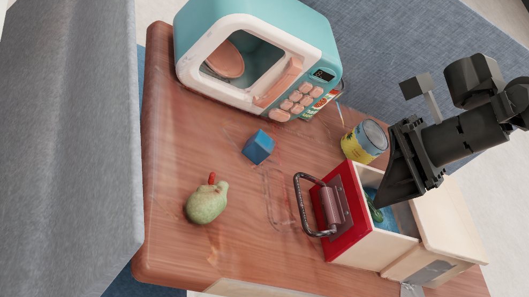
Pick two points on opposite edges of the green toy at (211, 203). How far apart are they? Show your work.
Physical span ≈ 4.0 cm
Endpoints: (196, 190), (221, 212)
Span in the image = √((221 - 196)² + (212 - 190)²) = 33 px
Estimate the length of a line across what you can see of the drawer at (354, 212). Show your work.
Physical span ≈ 16.4 cm
Endpoints: (337, 165), (375, 271)
Span in the image = √((375 - 337)² + (271 - 165)²) = 113 px
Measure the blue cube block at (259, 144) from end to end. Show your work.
Physical span ≈ 4.2 cm
Endpoints: (248, 158), (268, 136)
Span in the image = √((268 - 248)² + (158 - 136)²) = 30 px
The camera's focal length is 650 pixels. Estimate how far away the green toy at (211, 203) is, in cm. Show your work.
Distance = focal length · physical span / span in the image = 650 · 4.0 / 33 = 78.8 cm
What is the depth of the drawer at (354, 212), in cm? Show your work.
Distance = focal length · physical span / span in the image = 650 · 16.4 / 113 = 94.3 cm
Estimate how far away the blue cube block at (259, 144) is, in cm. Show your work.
Distance = focal length · physical span / span in the image = 650 · 4.2 / 30 = 91.0 cm
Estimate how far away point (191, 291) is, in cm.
156.2
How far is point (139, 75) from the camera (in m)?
1.161
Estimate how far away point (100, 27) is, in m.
0.761
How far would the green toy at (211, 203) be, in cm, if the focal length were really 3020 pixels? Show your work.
Distance = focal length · physical span / span in the image = 3020 · 4.0 / 33 = 366.1 cm
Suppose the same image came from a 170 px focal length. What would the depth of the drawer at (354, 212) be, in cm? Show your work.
Distance = focal length · physical span / span in the image = 170 · 16.4 / 113 = 24.7 cm
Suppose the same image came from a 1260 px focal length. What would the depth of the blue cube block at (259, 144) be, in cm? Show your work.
Distance = focal length · physical span / span in the image = 1260 · 4.2 / 30 = 176.4 cm
